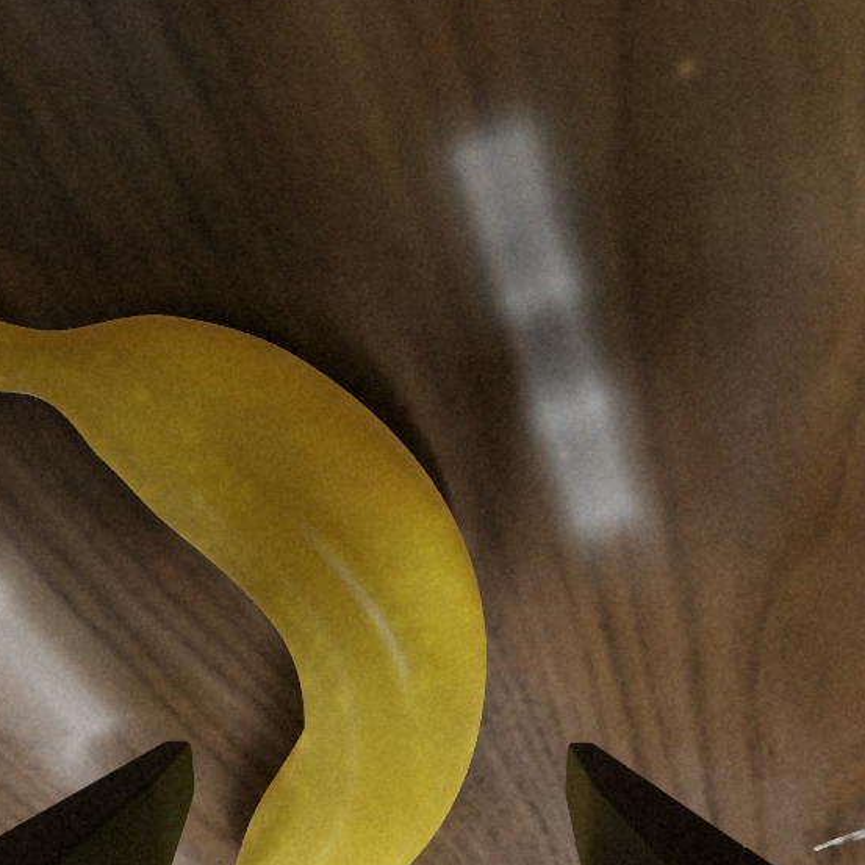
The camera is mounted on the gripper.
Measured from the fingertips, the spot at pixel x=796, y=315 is 102 millimetres away.
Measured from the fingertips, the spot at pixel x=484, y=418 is 60 millimetres away.
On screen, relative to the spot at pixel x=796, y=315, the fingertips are lower.
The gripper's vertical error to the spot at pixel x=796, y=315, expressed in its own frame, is 72 millimetres up.
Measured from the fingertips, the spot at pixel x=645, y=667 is 71 millimetres away.
